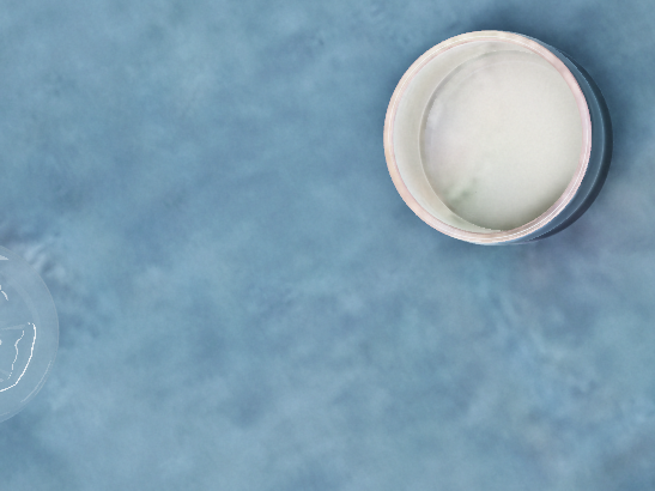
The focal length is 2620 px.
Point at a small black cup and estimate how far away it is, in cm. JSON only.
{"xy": [519, 114], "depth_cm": 72.3}
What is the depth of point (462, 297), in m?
0.729
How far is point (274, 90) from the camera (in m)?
0.743
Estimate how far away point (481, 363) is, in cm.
72.7
